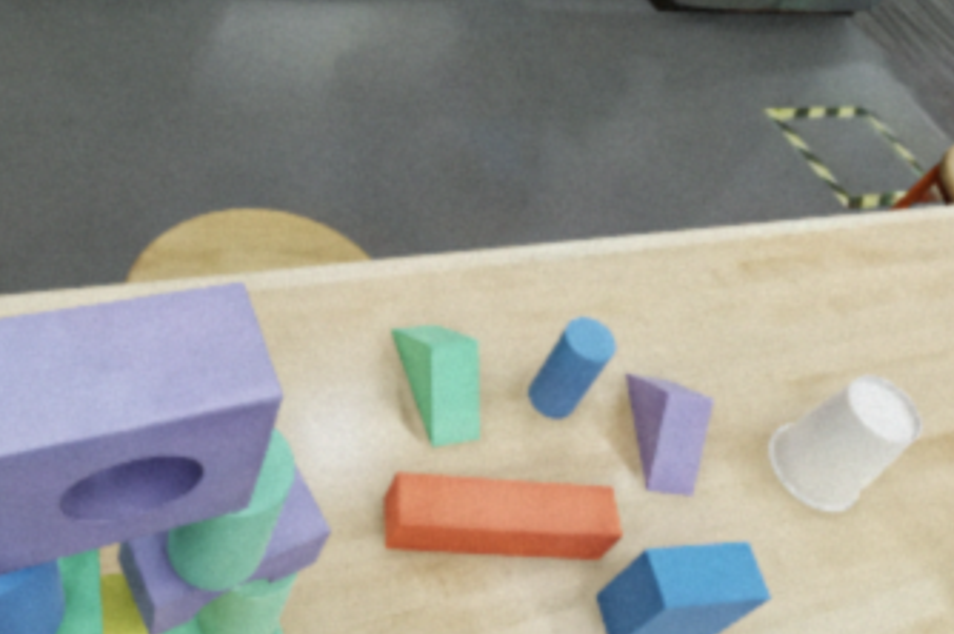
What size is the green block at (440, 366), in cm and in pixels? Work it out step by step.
Real size ≈ 9.0 cm
Edges: (433, 325), (453, 444)
Size in pixels = sqrt((453 - 433)^2 + (444 - 325)^2) = 121 px
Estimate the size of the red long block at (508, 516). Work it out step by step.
Real size ≈ 15.6 cm
Edges: (382, 510), (619, 523)
Size in pixels = sqrt((619 - 382)^2 + (523 - 510)^2) = 237 px
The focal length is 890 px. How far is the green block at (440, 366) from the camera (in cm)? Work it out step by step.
Distance = focal length * real size / size in pixels = 890 * 9.0 / 121 = 66.2 cm
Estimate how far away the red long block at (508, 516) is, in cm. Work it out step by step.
Distance = focal length * real size / size in pixels = 890 * 15.6 / 237 = 58.6 cm
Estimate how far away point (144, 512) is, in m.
0.255
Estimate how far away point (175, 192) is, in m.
2.012
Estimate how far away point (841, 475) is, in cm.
66.1
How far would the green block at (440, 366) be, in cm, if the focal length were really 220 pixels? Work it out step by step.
Distance = focal length * real size / size in pixels = 220 * 9.0 / 121 = 16.4 cm
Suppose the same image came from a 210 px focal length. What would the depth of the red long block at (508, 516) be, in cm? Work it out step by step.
Distance = focal length * real size / size in pixels = 210 * 15.6 / 237 = 13.8 cm
